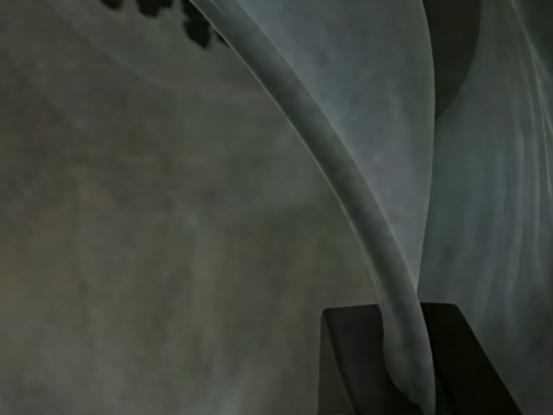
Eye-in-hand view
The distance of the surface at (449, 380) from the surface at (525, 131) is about 5.0 cm.
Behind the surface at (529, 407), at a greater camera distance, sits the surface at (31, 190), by 4.2 cm.
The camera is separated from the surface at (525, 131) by 18.6 cm.
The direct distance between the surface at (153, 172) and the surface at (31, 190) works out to 2.3 cm.
